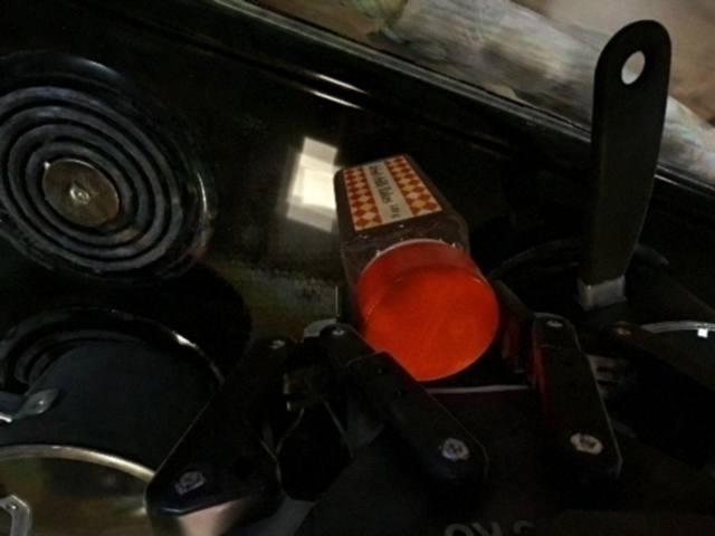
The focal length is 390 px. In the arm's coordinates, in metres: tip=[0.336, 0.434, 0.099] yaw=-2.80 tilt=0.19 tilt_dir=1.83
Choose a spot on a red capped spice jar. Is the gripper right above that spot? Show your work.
Red capped spice jar: pixel (402, 214)
Where the gripper would land: (411, 281)
Offset right in the image ≈ -0.004 m
Offset up in the image ≈ 0.032 m
Image right, in the arm's axes = (cos(yaw), sin(yaw)) = (cos(-2.80), sin(-2.80)) = (-0.942, -0.335)
Image up, in the arm's axes = (-sin(yaw), cos(yaw)) = (0.335, -0.942)
Move = offset right × image right + offset up × image up = -0.004 × (-0.942, -0.335) + 0.032 × (0.335, -0.942) = (0.014, -0.029) m
Goal = tip + move = (0.336, 0.434) + (0.014, -0.029) = (0.350, 0.405) m
Distance to move = √(0.014² + (-0.029)²) = 0.032 m
Lined up (within 0.02 m)? 0.032 ≥ 0.02, so no
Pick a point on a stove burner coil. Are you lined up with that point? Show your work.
Stove burner coil: pixel (67, 347)
Where the gripper would land: (411, 281)
Offset right in the image ≈ -0.301 m
Offset up in the image ≈ -0.155 m
Image right, in the arm's axes = (cos(yaw), sin(yaw)) = (cos(-2.80), sin(-2.80)) = (-0.942, -0.335)
Image up, in the arm's axes = (-sin(yaw), cos(yaw)) = (0.335, -0.942)
Move = offset right × image right + offset up × image up = -0.301 × (-0.942, -0.335) + (-0.155) × (0.335, -0.942) = (0.232, 0.247) m
Goal = tip + move = (0.336, 0.434) + (0.232, 0.247) = (0.568, 0.681) m
Distance to move = √(0.232² + 0.247²) = 0.339 m
Lined up (within 0.02 m)? 0.339 ≥ 0.02, so no
